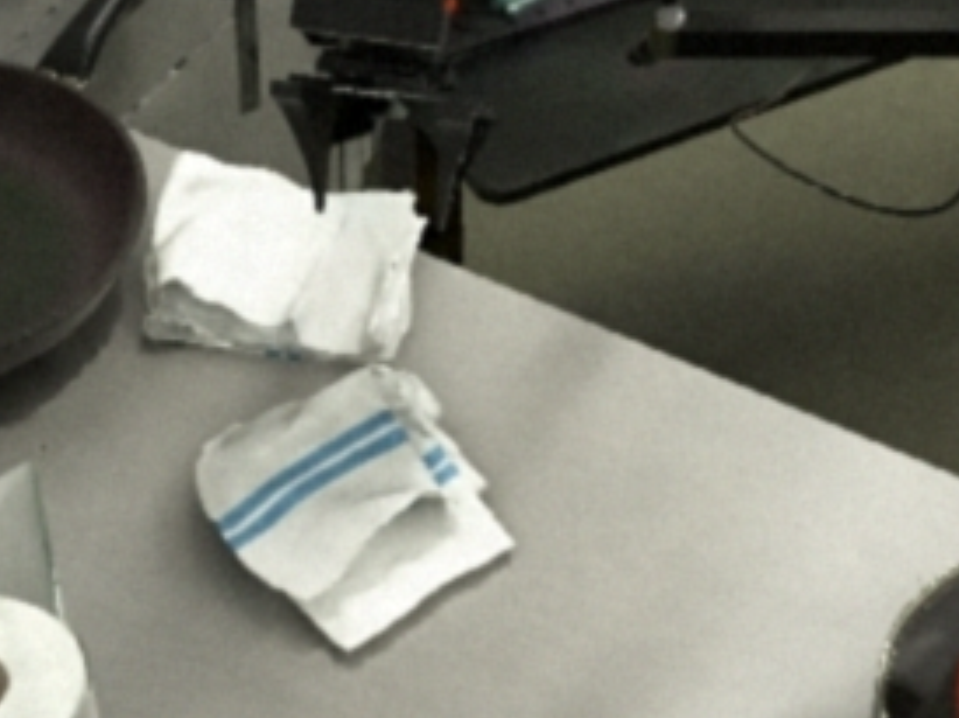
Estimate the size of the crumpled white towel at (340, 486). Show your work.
Physical size: about 15.3 cm
Edge pixels: (286, 403), (416, 602)
Apparent size = sqrt((416 - 286)^2 + (602 - 403)^2) = 238 px
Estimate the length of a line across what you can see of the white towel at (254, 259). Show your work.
Physical size: about 18.4 cm
Edge pixels: (147, 241), (408, 285)
Apparent size = sqrt((408 - 147)^2 + (285 - 241)^2) = 265 px
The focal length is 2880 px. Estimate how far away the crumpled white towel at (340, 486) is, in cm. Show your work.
Distance = focal length * physical size / apparent size = 2880 * 15.3 / 238 = 185.1 cm
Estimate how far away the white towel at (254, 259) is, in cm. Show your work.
Distance = focal length * physical size / apparent size = 2880 * 18.4 / 265 = 200.0 cm
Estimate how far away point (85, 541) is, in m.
1.84
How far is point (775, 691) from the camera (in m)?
1.77
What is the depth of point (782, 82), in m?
2.15
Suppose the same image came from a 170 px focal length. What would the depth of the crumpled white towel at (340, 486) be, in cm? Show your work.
Distance = focal length * physical size / apparent size = 170 * 15.3 / 238 = 10.9 cm
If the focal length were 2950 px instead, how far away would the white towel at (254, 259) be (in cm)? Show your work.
Distance = focal length * physical size / apparent size = 2950 * 18.4 / 265 = 204.8 cm
